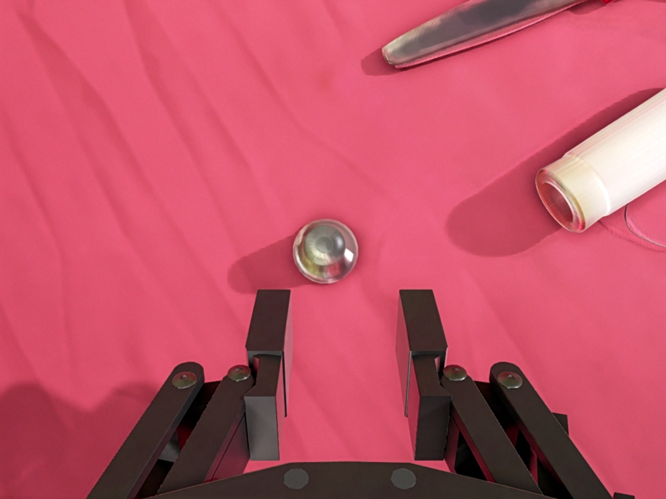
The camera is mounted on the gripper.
Input: I want to know how far the white thread spool at <575, 185> is from the camera. Answer in a sentence.
Output: It's about 18.1 cm away.
Input: Give me the depth of the thimble at <313, 253>. Tell me briefly.
Output: Maybe 18.3 cm.
Input: What's the z-distance of point <581, 278> from the camera? Tell me briefly.
Output: Estimated at 20.0 cm.
Input: How far away from the viewer does point <432, 180> sit? Answer in a sentence.
Output: Point <432, 180> sits about 20.3 cm away.
Input: Report the point-to-point distance between point <432, 180> and the white thread spool at <575, 185>. Tell me briefly.
Output: Estimated: 4.3 cm.
